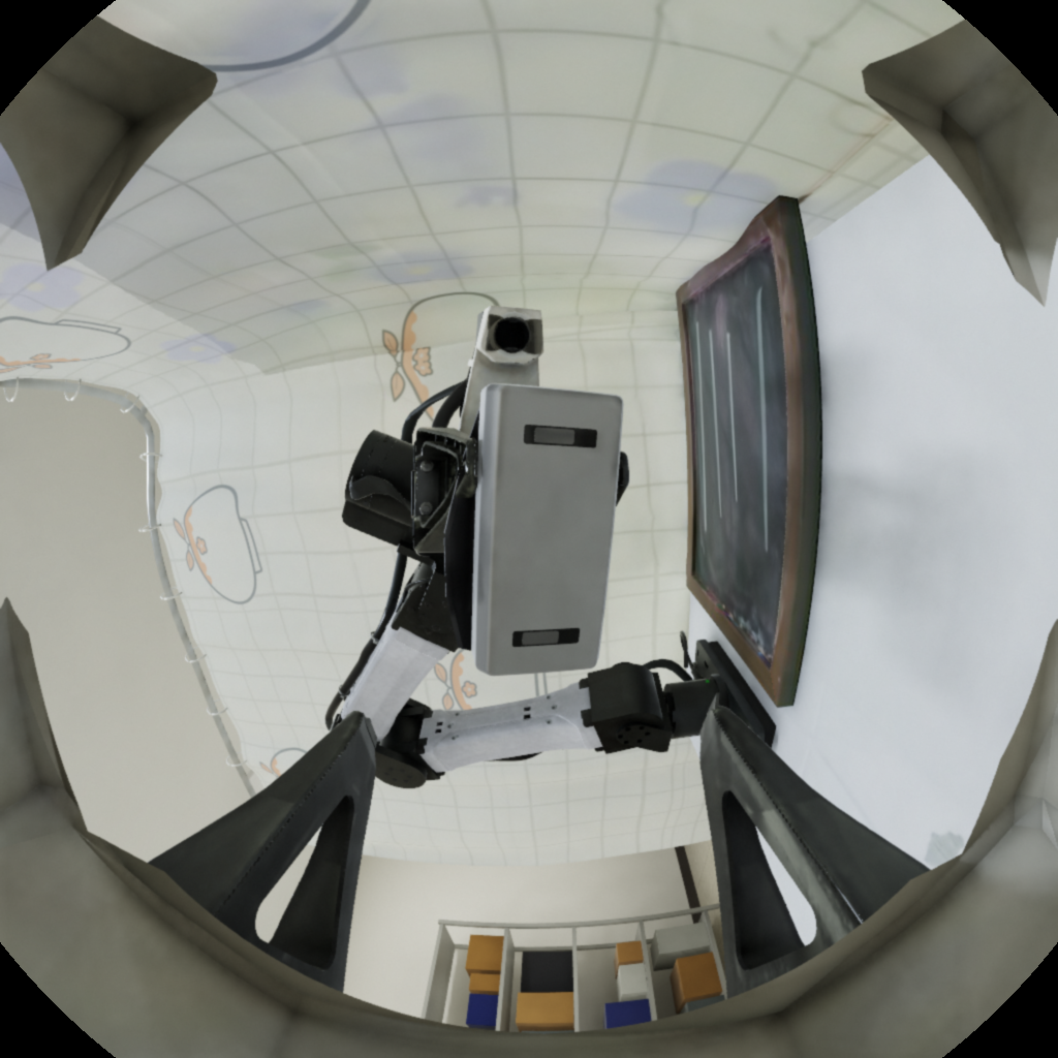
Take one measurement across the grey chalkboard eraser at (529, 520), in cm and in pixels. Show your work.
True span ≈ 10.7 cm
Edges: (514, 674), (543, 386)
Apparent span = √((543 - 514)² + (674 - 386)²) = 289 px
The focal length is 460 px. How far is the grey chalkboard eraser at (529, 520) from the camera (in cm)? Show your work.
Depth = focal length × true span / apparent span = 460 × 10.7 / 289 = 17.0 cm
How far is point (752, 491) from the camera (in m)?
0.385
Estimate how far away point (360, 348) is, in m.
0.573
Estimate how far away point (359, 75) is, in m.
0.131
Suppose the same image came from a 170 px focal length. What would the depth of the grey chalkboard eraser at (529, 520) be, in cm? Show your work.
Depth = focal length × true span / apparent span = 170 × 10.7 / 289 = 6.3 cm
